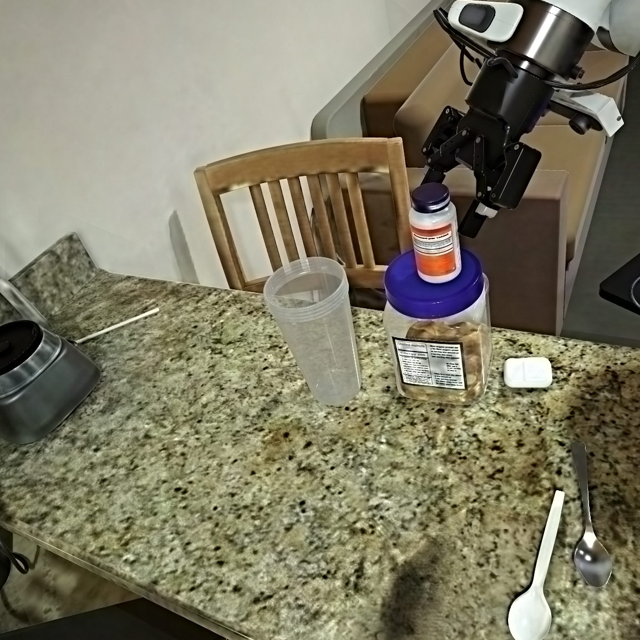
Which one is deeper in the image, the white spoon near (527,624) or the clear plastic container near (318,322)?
The clear plastic container.
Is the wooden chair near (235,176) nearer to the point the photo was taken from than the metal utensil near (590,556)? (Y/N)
N.
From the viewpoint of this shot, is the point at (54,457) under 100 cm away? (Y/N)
Y.
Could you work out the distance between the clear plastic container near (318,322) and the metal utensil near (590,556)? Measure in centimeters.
36.6 cm.
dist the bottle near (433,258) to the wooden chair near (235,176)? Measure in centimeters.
79.8 cm.
